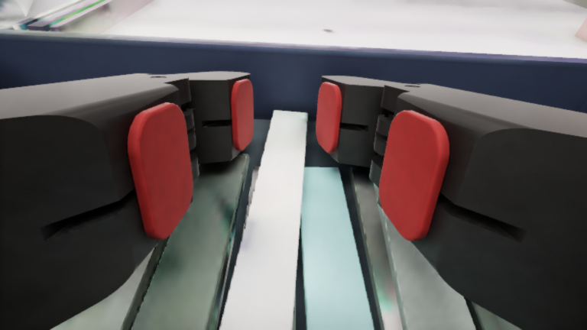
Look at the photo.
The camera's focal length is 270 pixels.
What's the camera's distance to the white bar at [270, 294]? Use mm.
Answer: 98
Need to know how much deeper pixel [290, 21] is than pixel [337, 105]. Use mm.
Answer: 257
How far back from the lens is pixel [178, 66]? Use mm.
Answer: 171
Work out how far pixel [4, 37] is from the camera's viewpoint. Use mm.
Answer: 160
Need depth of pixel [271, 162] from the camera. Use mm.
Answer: 148
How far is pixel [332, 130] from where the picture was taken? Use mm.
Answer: 130
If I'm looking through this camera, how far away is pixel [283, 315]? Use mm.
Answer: 93
